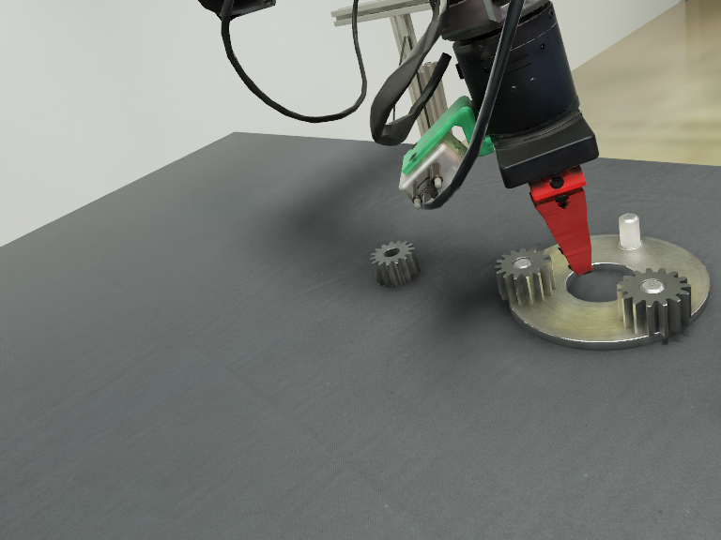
Q1. Figure out whether pixel column 611, row 459 or the metal planetary gear at pixel column 631, row 307 is nearer the camera.
A1. pixel column 611, row 459

Q2. Figure out whether pixel column 465, row 418 or pixel column 592, row 483 is nearer the camera.
A2. pixel column 592, row 483

Q3. Figure out whether pixel column 268, row 407 or pixel column 631, row 466 is nearer the camera.
A3. pixel column 631, row 466

